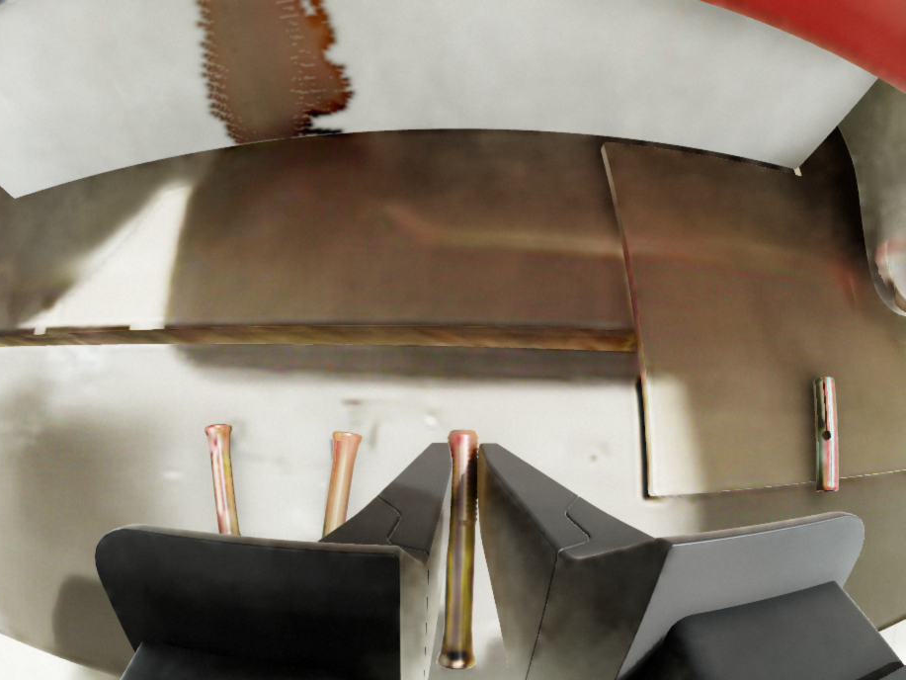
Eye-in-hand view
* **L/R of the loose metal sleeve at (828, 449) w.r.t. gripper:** right
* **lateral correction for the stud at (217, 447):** left
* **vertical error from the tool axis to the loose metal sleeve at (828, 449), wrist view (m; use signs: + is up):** -0.011
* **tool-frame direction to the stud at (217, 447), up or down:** down
